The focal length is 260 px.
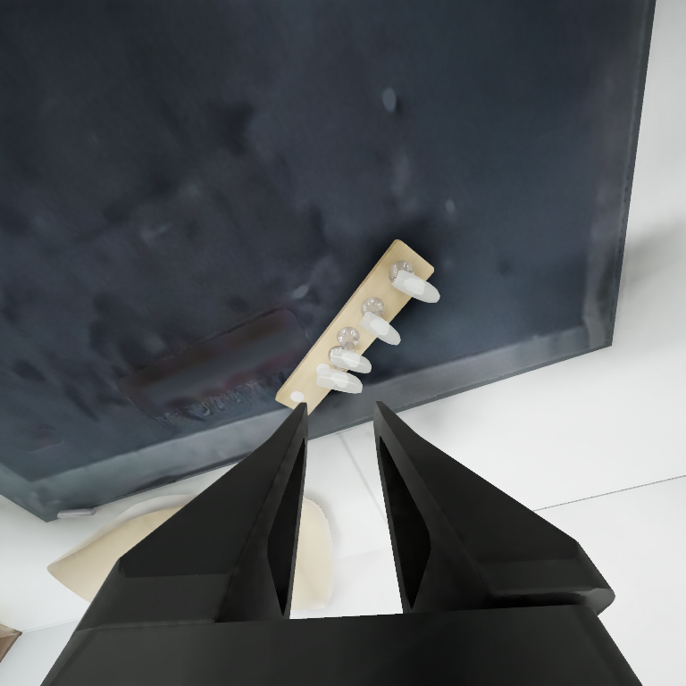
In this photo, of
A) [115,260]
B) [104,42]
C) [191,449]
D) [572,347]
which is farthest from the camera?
[191,449]

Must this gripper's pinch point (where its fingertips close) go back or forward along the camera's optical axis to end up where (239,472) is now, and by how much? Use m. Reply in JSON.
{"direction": "back", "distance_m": 0.054}

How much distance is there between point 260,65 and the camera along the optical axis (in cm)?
9.7

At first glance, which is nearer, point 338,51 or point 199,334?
point 338,51

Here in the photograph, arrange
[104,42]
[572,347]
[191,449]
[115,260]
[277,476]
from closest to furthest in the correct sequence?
[277,476], [104,42], [115,260], [572,347], [191,449]

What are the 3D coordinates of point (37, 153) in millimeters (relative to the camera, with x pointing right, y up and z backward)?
(-126, 78, -107)

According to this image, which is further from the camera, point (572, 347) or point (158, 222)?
point (572, 347)

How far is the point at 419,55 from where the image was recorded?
0.097 m

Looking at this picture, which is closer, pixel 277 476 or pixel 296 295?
pixel 277 476

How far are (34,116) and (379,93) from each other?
135mm

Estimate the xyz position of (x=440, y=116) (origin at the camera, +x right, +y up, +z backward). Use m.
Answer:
(0.040, 0.092, -0.106)

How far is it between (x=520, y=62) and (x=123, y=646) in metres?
0.185

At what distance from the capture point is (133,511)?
0.202 metres

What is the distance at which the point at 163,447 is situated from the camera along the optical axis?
18.6 centimetres

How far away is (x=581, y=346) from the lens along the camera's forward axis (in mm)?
158

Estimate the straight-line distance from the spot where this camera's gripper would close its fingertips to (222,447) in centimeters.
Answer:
12.1

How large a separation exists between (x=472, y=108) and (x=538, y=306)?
4.02 inches

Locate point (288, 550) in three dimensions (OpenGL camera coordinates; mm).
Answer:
(-17, -65, -81)

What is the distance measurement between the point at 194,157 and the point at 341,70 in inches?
2.68

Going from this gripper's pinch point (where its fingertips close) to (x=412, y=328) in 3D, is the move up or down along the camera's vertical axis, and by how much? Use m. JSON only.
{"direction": "up", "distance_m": 0.039}

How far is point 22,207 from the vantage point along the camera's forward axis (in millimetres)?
115

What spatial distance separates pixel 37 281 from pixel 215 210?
0.100m

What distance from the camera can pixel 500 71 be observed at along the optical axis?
0.100 metres

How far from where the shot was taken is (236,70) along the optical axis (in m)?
0.097

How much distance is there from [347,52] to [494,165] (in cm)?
7.4

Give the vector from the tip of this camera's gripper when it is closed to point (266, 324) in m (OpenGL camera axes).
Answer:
(-0.042, 0.041, -0.030)

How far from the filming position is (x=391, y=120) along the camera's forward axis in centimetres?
10.6
